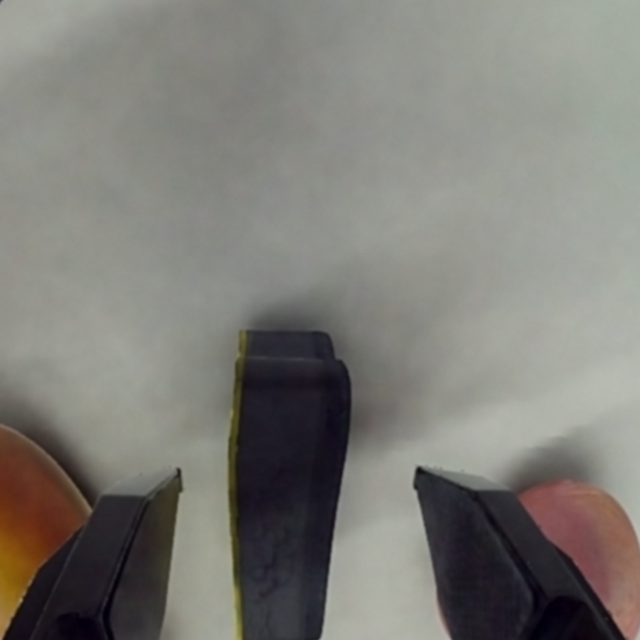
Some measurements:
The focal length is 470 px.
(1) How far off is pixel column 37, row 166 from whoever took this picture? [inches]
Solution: Somewhere near 3.7 inches.
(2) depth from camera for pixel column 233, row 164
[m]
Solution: It's 0.100 meters away.
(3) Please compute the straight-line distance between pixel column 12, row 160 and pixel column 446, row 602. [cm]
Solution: I get 13.3 centimeters.
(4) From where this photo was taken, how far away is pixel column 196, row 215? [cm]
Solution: 10.1 centimeters from the camera.
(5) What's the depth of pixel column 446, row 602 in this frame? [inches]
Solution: 2.9 inches from the camera.
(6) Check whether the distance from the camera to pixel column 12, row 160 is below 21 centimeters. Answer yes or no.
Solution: yes
